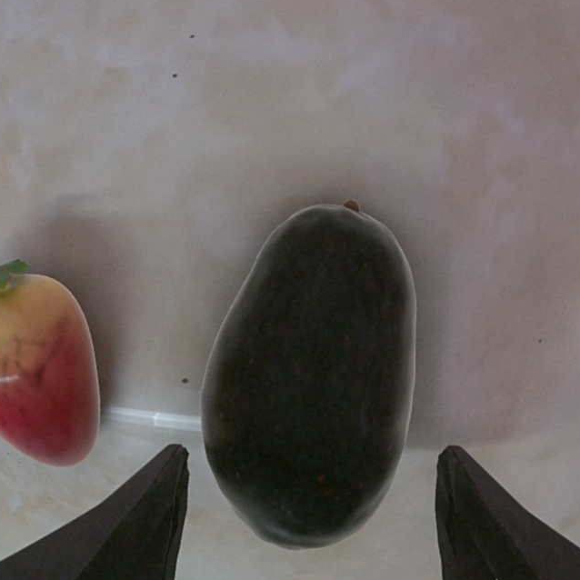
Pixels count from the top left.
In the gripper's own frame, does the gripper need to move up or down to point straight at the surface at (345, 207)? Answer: up
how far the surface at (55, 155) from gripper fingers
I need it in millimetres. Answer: approximately 125 mm
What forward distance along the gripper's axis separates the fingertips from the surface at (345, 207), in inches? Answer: approximately 0.9 in
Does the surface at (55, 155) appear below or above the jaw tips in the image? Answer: above
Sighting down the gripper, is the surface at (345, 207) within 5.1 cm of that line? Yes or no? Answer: no
